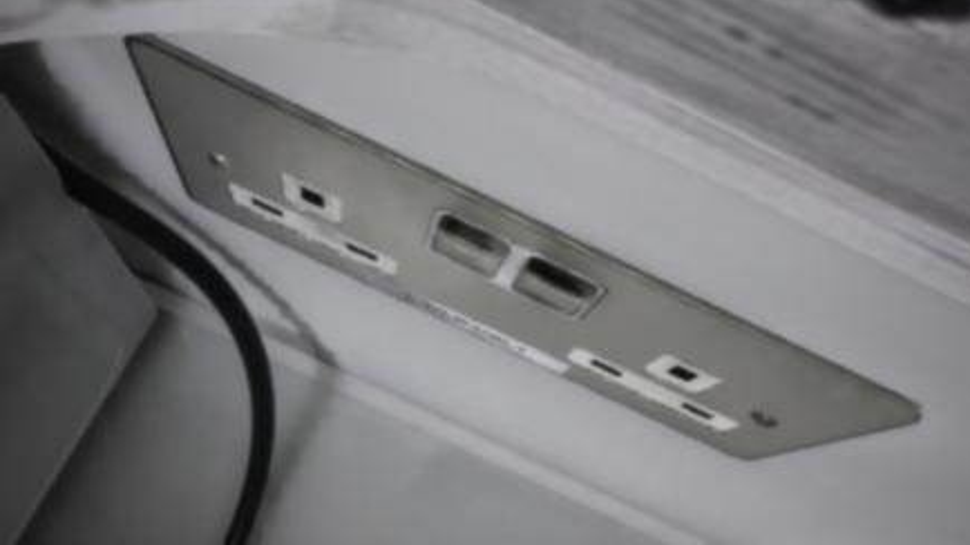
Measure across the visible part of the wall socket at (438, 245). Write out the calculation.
True size: about 14.5 cm
Edge pixels: (152, 108), (841, 439)
Apparent size = sqrt((841 - 152)^2 + (439 - 108)^2) = 764 px
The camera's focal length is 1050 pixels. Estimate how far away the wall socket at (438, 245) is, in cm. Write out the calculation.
Depth = focal length * true size / apparent size = 1050 * 14.5 / 764 = 19.9 cm
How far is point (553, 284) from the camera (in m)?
0.18
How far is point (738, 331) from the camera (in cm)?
17.4
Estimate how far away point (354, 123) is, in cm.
16.6
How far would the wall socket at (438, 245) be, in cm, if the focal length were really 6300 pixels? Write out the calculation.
Depth = focal length * true size / apparent size = 6300 * 14.5 / 764 = 119.6 cm
